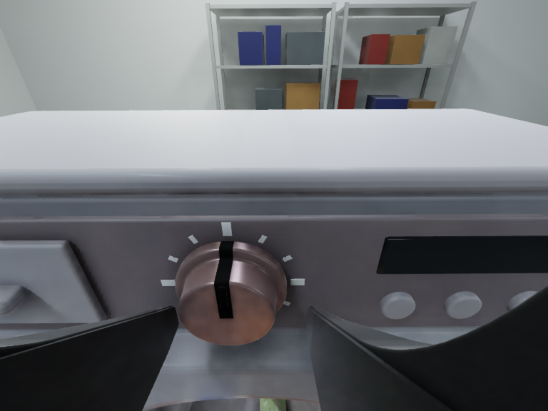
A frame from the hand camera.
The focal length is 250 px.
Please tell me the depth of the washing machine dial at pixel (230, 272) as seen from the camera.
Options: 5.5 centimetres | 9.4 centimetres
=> 9.4 centimetres
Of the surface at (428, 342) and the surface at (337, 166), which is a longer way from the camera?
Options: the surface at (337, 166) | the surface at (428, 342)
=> the surface at (428, 342)
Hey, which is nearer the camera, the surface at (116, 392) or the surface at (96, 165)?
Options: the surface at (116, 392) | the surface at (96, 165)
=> the surface at (116, 392)
